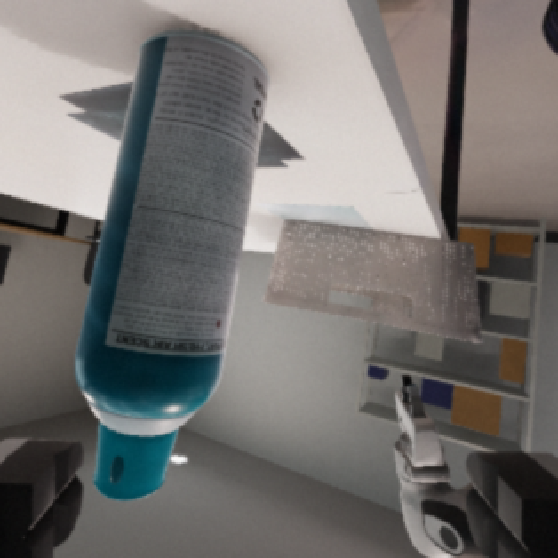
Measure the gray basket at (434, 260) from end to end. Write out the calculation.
Actual size ≈ 28.7 cm
Opposite edges: (275, 255), (477, 293)
Apparent size = √((477 − 275)² + (293 − 255)²) = 206 px
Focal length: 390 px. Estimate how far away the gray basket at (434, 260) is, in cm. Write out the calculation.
Depth = focal length × actual size / apparent size = 390 × 28.7 / 206 = 54.3 cm
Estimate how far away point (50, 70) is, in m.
0.225
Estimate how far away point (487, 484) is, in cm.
7.2
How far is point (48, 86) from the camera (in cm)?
24.7
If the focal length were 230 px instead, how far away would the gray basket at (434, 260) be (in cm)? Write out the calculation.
Depth = focal length × actual size / apparent size = 230 × 28.7 / 206 = 32.0 cm
